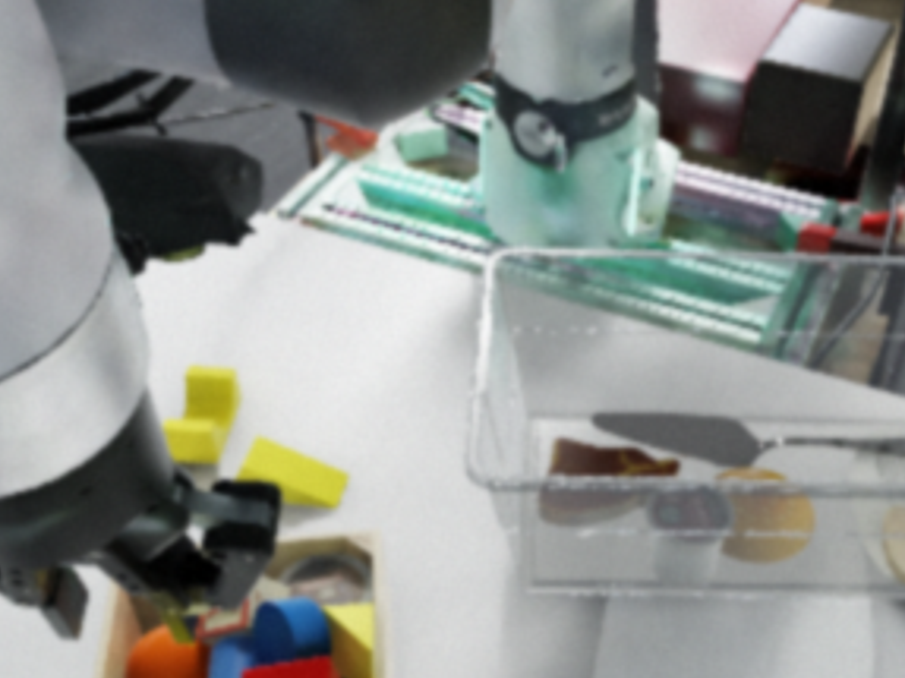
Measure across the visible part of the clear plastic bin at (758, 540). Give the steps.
Actual size ~ 21.1 cm
Opposite edges: (796, 598), (803, 252)
Size in pixels = sqrt((803 - 796)**2 + (598 - 252)**2) = 346 px
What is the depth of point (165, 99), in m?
0.353
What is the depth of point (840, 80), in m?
1.119
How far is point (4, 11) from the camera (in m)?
0.210
